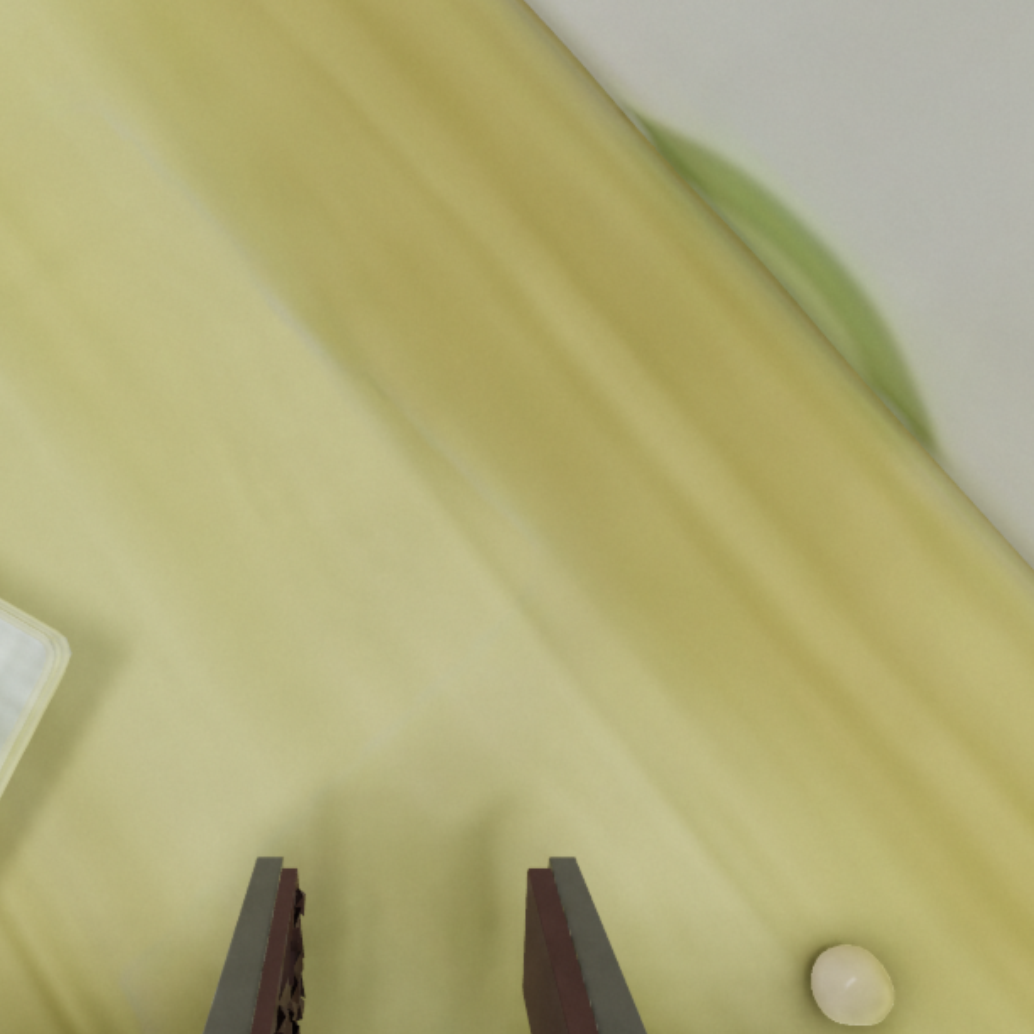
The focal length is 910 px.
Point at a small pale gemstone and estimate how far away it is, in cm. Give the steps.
Location: (859, 979)
Edges: (810, 985), (891, 985)
Apparent size = 891 - 810 = 81 px
Real size ≈ 1.4 cm
Depth = focal length × real size / apparent size = 910 × 1.4 / 81 = 15.7 cm
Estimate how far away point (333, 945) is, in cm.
16.9
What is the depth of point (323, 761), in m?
0.177
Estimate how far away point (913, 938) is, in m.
0.170
